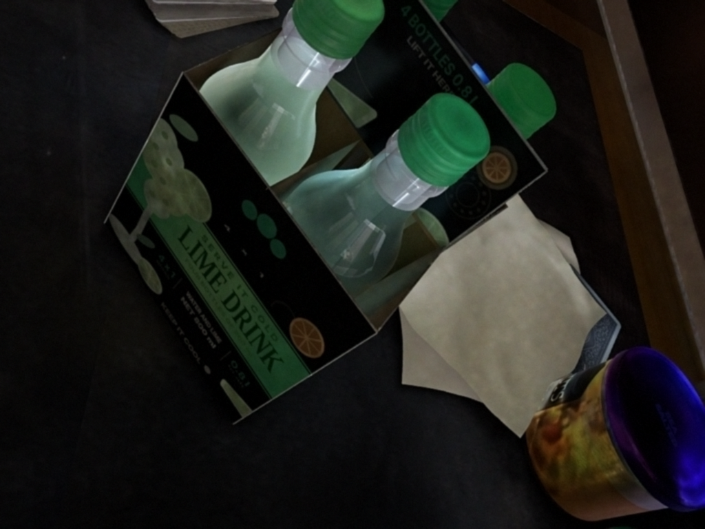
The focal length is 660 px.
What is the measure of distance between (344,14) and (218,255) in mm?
107

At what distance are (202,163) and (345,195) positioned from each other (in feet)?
0.178

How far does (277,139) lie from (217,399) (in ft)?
0.421

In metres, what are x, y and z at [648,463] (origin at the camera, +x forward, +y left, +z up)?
(0.339, -0.151, -0.102)

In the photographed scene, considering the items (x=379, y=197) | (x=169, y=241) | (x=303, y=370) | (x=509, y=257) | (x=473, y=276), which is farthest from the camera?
(x=509, y=257)

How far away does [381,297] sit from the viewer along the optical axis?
0.263 meters

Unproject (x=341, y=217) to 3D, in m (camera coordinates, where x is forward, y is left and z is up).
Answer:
(0.230, 0.004, 0.016)

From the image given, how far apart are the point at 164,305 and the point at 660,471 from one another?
0.861ft

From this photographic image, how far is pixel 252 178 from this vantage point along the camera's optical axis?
0.228 m

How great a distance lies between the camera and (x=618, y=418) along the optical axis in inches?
13.42

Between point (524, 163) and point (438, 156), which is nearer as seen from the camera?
point (438, 156)

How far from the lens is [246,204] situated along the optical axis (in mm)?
236

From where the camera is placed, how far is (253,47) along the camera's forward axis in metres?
0.256

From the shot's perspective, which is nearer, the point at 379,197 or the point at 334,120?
the point at 379,197

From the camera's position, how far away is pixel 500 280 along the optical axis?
435mm

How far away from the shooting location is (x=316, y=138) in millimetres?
277

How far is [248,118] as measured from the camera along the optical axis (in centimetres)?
23.1
